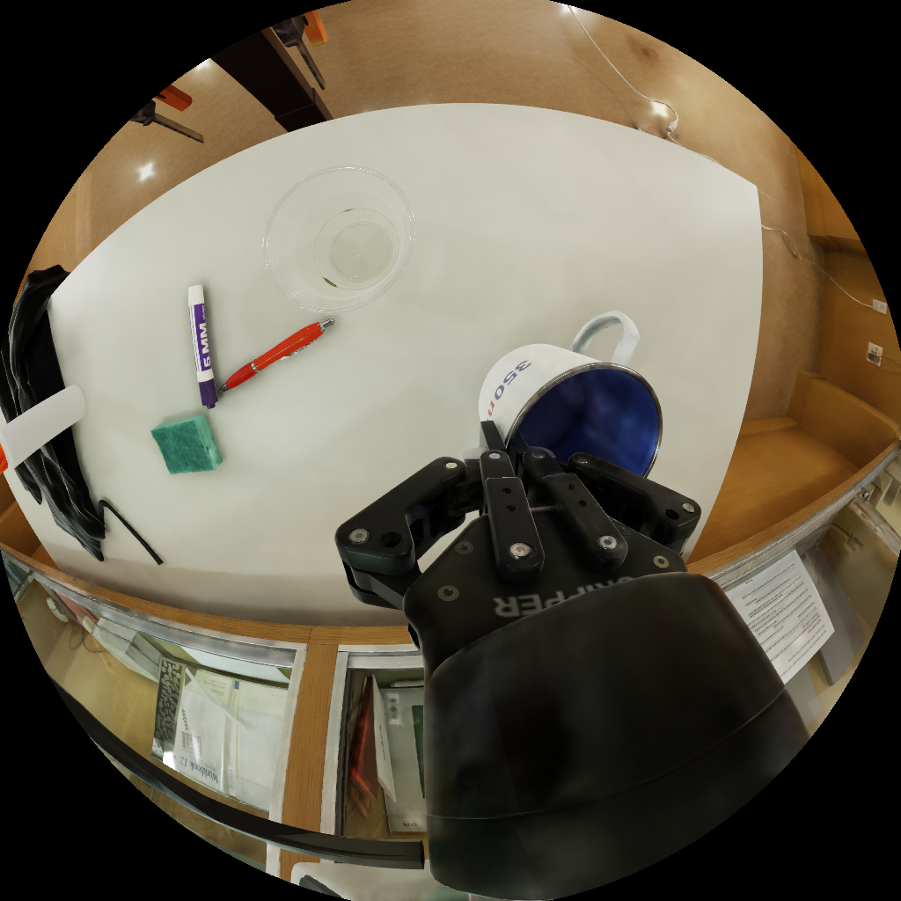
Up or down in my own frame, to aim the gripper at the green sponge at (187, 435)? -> down
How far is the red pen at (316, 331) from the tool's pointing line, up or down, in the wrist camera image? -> 52 mm up
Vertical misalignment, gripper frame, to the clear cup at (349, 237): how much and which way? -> 128 mm up
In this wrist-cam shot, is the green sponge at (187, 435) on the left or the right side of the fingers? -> left
